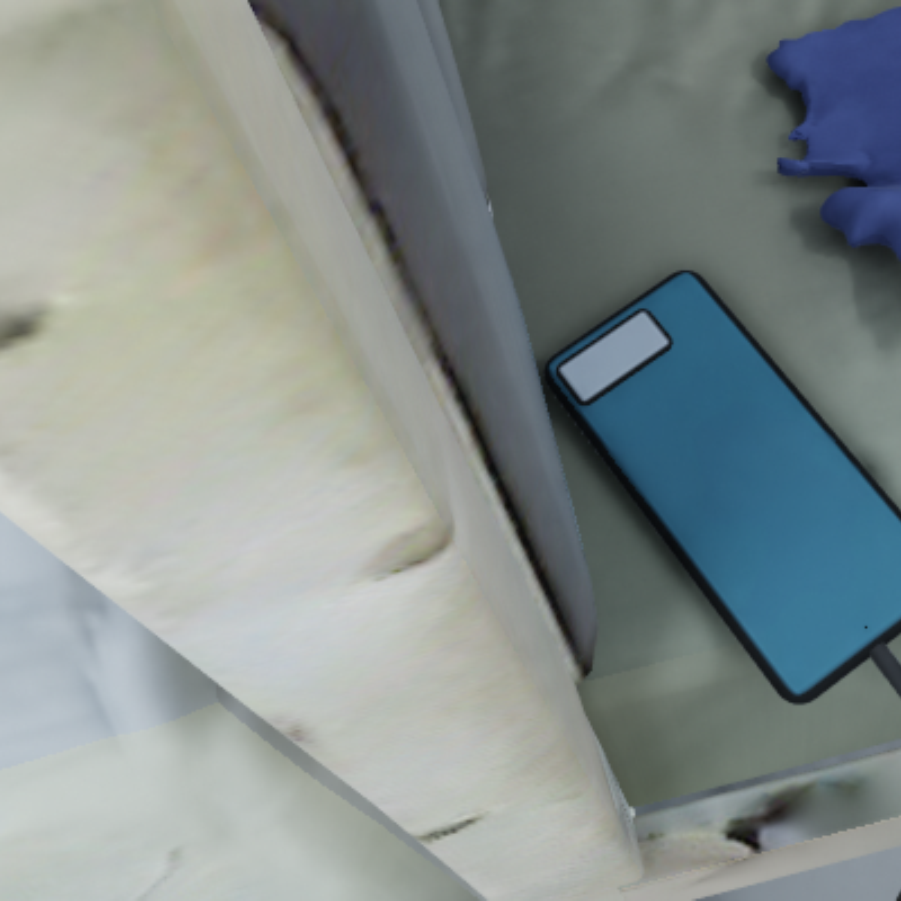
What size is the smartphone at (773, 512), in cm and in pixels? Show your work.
Actual size ≈ 15.3 cm
Endpoints: (621, 308), (874, 646)
Apparent size = √((874 − 621)² + (646 − 308)²) = 422 px
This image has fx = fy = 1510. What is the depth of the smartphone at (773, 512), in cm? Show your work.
Depth = focal length × actual size ÷ apparent size = 1510 × 15.3 ÷ 422 = 54.7 cm
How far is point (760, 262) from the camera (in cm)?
56.4
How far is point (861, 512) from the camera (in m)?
0.510
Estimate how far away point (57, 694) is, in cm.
42.0
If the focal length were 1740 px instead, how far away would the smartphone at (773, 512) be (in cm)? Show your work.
Depth = focal length × actual size ÷ apparent size = 1740 × 15.3 ÷ 422 = 63.1 cm
